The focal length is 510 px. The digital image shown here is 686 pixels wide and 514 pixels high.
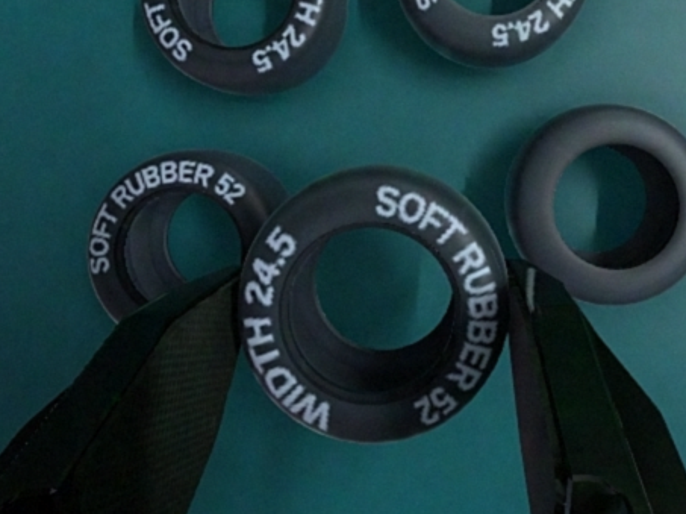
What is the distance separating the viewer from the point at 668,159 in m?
0.104

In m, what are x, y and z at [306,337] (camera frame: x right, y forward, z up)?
(-0.005, 0.118, -0.014)

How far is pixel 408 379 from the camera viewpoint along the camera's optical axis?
0.374 ft

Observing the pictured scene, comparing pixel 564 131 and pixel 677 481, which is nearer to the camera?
pixel 677 481

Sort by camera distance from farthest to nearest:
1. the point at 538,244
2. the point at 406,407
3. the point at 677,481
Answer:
1. the point at 538,244
2. the point at 406,407
3. the point at 677,481

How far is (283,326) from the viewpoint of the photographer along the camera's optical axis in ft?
0.321

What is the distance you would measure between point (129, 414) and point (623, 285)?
0.323ft

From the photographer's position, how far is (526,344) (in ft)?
0.241

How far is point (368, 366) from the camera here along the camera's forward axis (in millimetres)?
117

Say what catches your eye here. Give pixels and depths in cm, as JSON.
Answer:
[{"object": "lettered tire", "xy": [471, 335], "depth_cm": 9.0}]

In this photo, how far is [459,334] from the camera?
0.298 ft

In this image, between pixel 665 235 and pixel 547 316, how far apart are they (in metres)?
0.078

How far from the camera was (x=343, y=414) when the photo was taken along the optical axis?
0.322ft

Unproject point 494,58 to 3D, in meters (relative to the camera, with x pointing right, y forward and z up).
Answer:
(0.038, 0.112, 0.048)

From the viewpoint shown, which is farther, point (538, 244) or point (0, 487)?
point (538, 244)

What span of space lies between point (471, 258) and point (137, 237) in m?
0.103

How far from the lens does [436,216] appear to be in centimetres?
8.7

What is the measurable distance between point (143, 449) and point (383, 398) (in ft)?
0.121
